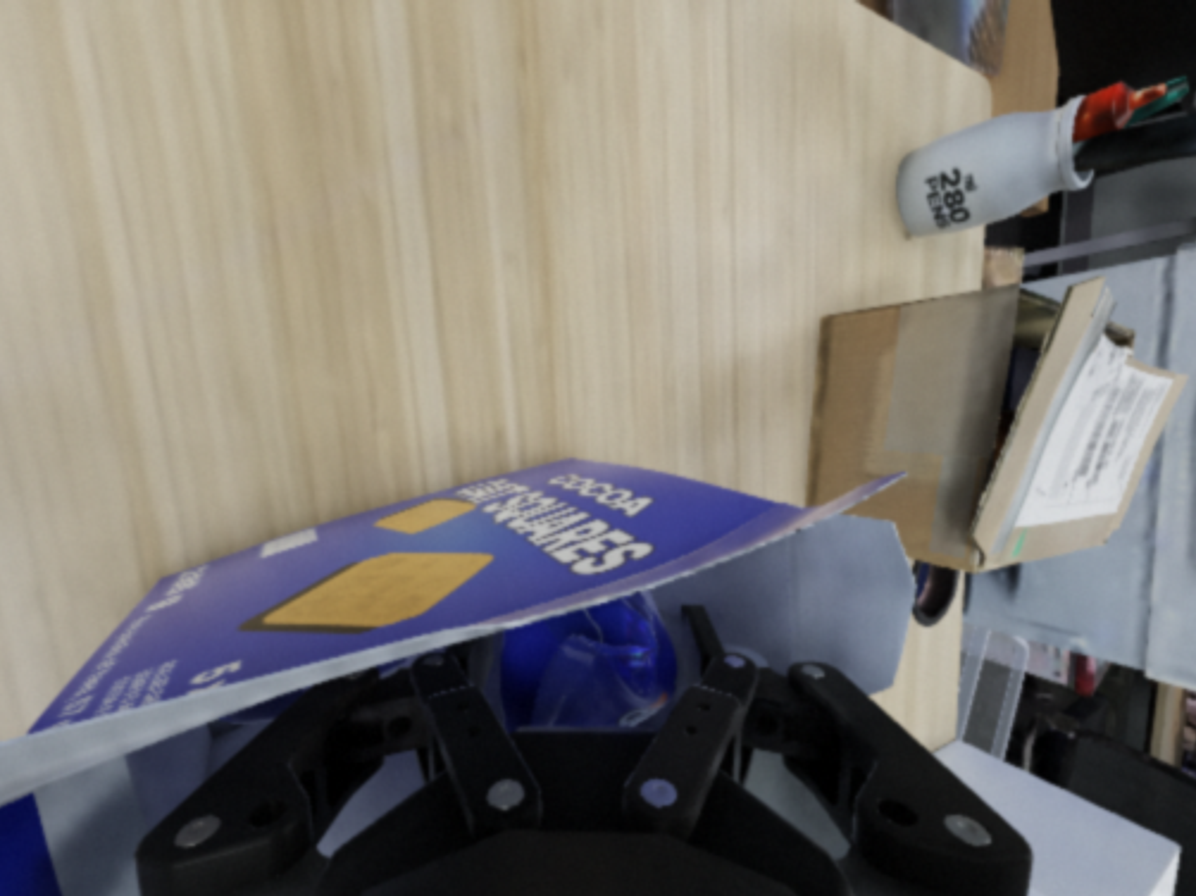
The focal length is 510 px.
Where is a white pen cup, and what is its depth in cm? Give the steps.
Location: (942, 168)
Endpoints: (982, 121), (1009, 216)
Size in pixels = √((1009 − 982)² + (216 − 121)²) = 99 px
Real size ≈ 6.6 cm
Depth = focal length × real size / size in pixels = 510 × 6.6 / 99 = 34.0 cm
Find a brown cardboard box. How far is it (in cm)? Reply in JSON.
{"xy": [1001, 465], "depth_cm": 25.6}
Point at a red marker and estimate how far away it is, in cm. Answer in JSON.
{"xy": [1113, 110], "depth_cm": 29.9}
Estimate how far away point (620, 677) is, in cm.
12.9
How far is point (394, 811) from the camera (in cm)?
9.0
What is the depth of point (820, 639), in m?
0.155
